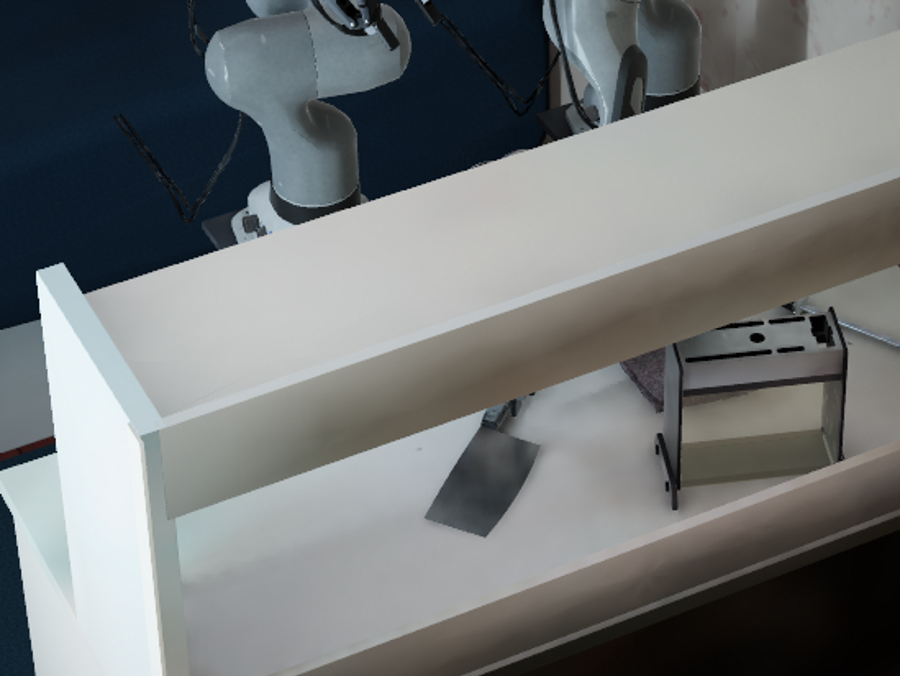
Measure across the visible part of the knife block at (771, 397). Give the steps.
Real span ≈ 23.4 cm
Opposite edges: (663, 427), (847, 377)
Apparent span = √((847 - 663)² + (427 - 377)²) = 191 px
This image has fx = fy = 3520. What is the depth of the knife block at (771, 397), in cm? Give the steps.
Distance = focal length × real span / apparent span = 3520 × 23.4 / 191 = 431.2 cm
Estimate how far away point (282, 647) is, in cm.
408.6
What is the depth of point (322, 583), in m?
4.17
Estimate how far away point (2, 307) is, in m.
5.28
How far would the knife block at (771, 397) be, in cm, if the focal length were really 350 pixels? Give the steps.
Distance = focal length × real span / apparent span = 350 × 23.4 / 191 = 42.9 cm
